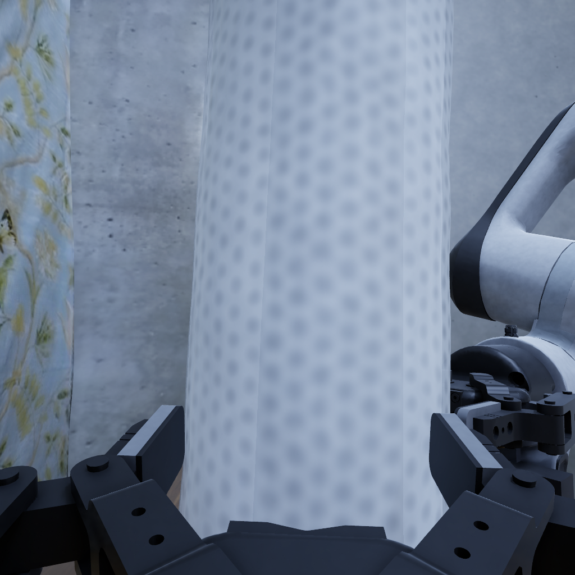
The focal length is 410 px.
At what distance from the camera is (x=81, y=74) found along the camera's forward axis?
0.926 m

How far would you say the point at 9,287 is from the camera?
532mm

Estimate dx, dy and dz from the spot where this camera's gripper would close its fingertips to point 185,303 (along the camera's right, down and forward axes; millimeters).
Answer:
(-222, -17, 720)

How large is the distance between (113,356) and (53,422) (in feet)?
0.678

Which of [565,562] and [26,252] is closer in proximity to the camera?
[565,562]

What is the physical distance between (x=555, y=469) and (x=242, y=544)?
0.325m

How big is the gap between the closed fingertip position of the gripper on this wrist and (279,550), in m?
0.075

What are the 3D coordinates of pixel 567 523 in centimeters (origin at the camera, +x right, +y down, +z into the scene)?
(6.0, 5.1, 8.9)

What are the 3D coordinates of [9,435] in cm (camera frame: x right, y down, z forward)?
(-36.1, 19.2, 53.7)

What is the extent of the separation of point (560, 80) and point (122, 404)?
1.216 metres

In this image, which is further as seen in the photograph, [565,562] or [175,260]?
[175,260]

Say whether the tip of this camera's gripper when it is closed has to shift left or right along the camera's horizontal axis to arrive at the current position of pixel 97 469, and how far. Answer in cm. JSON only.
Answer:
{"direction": "left", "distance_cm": 5.1}

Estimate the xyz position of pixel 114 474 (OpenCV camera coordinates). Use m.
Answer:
(-0.040, 0.044, 0.097)

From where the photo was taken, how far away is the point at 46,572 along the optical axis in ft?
1.406

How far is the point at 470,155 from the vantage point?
0.934 metres

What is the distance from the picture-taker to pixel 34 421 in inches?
23.66

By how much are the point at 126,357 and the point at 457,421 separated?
82.3cm

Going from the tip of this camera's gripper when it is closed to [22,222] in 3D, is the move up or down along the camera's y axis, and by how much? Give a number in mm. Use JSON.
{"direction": "up", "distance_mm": 140}

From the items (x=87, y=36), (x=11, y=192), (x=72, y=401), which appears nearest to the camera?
(x=11, y=192)

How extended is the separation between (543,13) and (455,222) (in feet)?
1.859

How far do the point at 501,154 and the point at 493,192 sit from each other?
0.312ft

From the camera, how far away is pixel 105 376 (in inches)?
33.23

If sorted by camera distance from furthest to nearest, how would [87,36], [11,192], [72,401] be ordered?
[87,36] → [72,401] → [11,192]

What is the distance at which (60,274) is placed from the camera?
68.5cm

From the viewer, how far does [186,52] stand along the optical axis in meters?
0.941

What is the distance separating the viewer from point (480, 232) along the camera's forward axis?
1.410 ft
